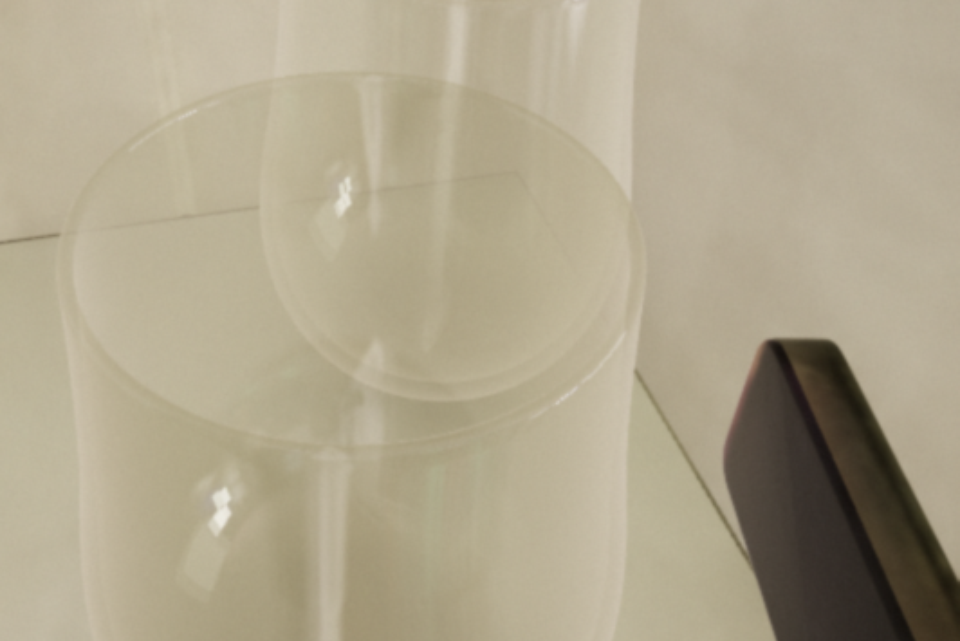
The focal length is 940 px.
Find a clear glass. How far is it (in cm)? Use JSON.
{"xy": [304, 334], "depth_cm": 18.7}
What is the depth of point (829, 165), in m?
0.163
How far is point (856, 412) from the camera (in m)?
0.085
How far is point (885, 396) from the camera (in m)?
0.158
